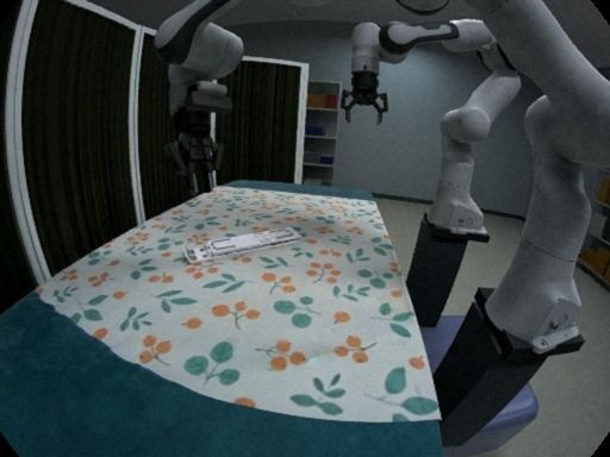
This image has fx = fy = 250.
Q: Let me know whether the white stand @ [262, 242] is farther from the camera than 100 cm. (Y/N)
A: N
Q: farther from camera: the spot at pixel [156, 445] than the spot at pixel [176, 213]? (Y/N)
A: N
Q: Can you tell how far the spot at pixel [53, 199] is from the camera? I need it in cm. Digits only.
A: 48.0
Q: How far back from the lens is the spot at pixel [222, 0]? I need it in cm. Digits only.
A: 24.6
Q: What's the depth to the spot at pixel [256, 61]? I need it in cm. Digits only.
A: 137.6
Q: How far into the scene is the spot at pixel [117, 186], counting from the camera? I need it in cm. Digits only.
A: 80.8
